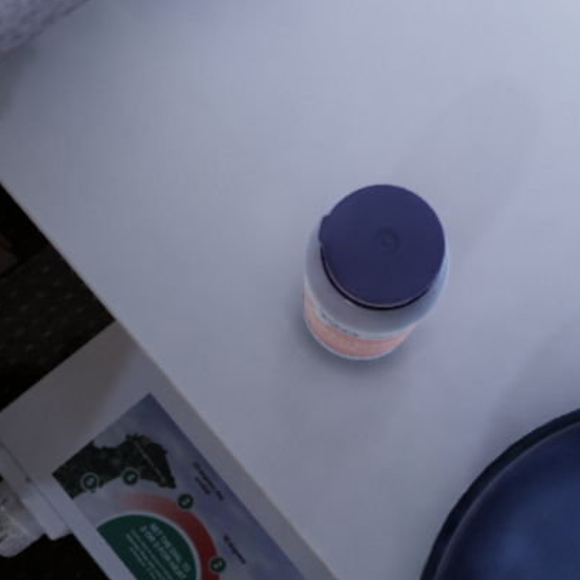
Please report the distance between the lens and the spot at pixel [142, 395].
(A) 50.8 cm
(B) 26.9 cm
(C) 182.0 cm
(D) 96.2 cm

(A)

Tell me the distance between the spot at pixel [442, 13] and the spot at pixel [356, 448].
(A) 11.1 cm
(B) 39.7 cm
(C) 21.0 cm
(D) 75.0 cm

(C)

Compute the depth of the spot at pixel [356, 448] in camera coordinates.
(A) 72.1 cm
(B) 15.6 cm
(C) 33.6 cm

(C)

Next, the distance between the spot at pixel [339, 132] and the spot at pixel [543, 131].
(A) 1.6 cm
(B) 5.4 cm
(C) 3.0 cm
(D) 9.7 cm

(D)

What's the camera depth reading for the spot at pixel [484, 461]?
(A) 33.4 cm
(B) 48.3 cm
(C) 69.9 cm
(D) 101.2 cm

(A)

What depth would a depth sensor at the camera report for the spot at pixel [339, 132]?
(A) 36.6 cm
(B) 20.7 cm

(A)

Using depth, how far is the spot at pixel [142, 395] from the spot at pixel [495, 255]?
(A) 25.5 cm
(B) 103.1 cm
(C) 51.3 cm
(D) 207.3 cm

(A)

